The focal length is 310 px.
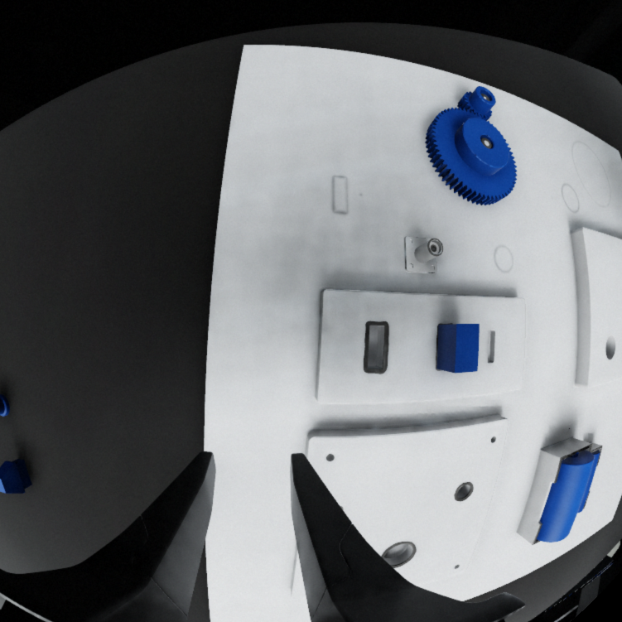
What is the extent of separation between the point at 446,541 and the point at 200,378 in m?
0.166

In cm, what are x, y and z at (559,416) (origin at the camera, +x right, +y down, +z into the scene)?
(16.8, 7.4, 15.7)

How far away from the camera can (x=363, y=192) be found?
148mm

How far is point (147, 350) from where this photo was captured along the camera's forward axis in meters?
0.138

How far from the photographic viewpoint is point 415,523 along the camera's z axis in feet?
0.440

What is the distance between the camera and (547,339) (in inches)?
6.20

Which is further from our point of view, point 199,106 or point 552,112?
point 552,112

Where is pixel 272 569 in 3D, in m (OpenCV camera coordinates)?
(-0.016, 0.145, 0.133)

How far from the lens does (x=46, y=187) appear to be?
13.3 centimetres

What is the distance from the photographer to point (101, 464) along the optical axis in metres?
0.131

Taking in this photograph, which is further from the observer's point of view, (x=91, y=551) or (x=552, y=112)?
(x=552, y=112)

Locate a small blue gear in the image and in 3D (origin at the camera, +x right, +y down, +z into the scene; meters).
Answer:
[472,100], at (0.106, -0.126, 0.146)

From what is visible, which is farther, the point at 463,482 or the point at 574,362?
the point at 574,362

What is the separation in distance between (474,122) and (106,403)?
25.2cm

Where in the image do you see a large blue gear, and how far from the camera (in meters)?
(450, 130), 0.146 meters

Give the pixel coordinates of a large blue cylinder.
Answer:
[571, 472]

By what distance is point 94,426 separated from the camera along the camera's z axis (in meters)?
0.132

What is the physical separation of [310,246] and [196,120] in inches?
3.98

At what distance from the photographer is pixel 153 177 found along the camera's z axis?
0.466 ft

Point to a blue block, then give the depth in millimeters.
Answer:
(13, 473), 109 millimeters

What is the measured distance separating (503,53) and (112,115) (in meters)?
0.336
